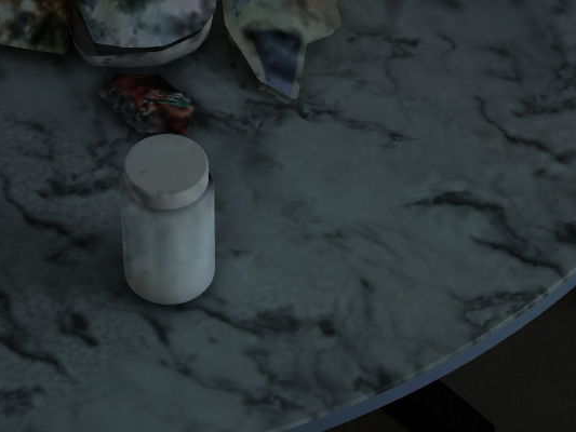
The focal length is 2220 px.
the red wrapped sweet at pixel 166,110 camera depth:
4.5ft
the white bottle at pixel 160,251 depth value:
4.1ft
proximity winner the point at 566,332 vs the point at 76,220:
The point at 76,220
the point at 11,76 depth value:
4.6ft
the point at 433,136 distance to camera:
4.5ft
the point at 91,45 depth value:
4.7ft
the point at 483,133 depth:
4.5ft
